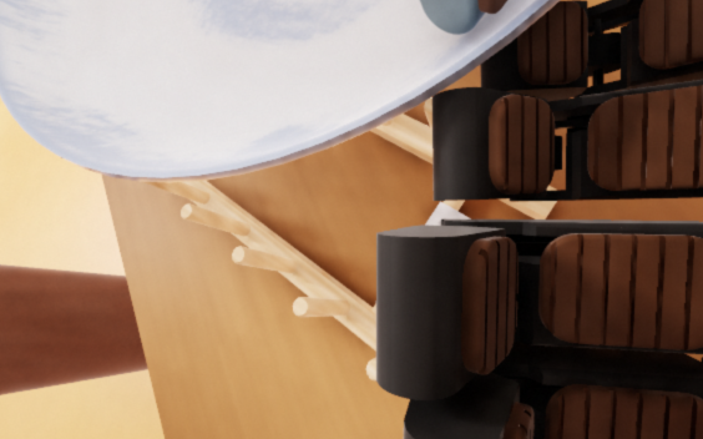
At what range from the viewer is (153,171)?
0.08 metres

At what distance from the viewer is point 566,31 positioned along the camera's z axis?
84 mm

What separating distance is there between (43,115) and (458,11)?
112 mm

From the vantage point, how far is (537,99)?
0.07 meters

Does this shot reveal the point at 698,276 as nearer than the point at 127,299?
Yes

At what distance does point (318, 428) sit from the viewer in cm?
20.8

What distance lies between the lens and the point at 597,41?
91 mm

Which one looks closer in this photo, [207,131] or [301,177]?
[207,131]

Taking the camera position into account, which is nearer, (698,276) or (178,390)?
(698,276)

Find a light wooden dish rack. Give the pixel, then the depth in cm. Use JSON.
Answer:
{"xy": [324, 288], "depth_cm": 21.0}

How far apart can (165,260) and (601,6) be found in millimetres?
278

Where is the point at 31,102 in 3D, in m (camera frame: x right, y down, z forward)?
(-0.091, -0.033, 0.111)

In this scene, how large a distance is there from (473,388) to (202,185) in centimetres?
24.0

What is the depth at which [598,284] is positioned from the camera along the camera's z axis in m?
0.06

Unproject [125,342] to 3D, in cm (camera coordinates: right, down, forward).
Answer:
(-32.5, 17.7, 55.0)

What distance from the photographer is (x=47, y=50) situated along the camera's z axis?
12.9cm

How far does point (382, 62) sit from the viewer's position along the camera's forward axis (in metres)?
0.10
